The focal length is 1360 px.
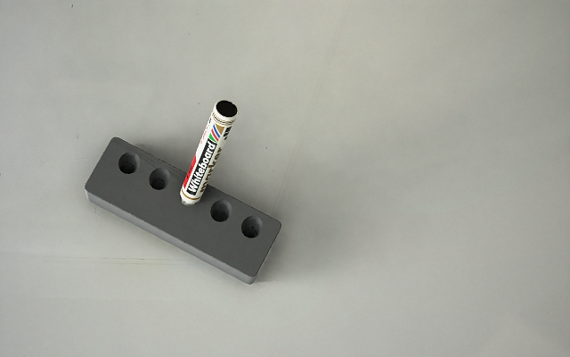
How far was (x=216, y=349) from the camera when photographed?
1.03 meters

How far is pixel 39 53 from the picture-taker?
107.6cm

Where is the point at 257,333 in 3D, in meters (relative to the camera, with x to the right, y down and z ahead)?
(-0.021, 0.118, 1.035)

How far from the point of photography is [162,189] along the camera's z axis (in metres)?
1.02

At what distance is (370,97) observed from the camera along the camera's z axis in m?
1.09

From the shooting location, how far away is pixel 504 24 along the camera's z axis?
1.11m

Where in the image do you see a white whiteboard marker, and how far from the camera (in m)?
(212, 136), 0.959 m

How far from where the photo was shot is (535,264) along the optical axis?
1.06m

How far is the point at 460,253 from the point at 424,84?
140mm

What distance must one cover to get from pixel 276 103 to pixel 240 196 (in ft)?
0.27

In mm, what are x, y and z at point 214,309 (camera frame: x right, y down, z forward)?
(-54, 100, 1037)

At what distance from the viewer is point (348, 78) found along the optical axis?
3.574ft

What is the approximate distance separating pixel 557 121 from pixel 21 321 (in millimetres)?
451

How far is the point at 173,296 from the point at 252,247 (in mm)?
75

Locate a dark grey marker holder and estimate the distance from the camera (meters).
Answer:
(128, 174), 1.023 meters

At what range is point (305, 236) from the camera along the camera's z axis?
1056mm
